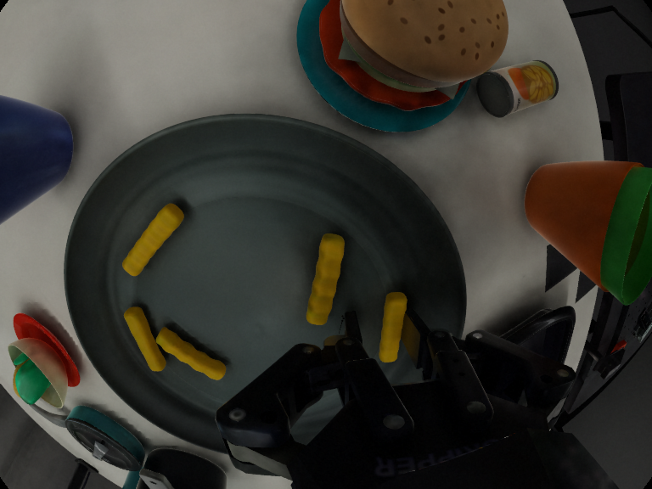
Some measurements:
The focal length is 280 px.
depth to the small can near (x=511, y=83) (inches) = 4
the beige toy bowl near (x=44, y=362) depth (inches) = 5
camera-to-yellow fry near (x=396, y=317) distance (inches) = 6
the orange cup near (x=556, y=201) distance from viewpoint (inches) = 5
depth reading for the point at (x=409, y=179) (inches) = 4
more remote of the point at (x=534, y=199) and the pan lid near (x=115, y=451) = pan lid near (x=115, y=451)
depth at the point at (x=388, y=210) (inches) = 6
